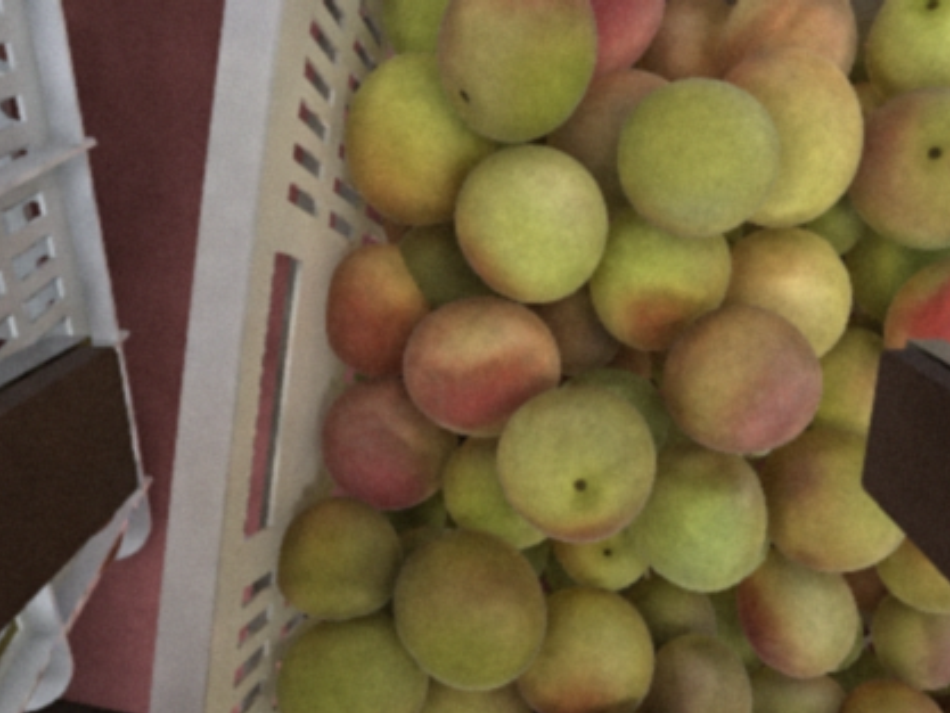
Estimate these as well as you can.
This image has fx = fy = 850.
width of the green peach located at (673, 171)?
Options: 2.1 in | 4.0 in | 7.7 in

2.1 in

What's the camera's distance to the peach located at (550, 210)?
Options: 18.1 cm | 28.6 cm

28.6 cm

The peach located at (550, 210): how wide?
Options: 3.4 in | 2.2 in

2.2 in

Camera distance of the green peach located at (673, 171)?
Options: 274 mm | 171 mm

274 mm

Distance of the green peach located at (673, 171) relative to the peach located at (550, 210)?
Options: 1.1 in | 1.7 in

1.7 in

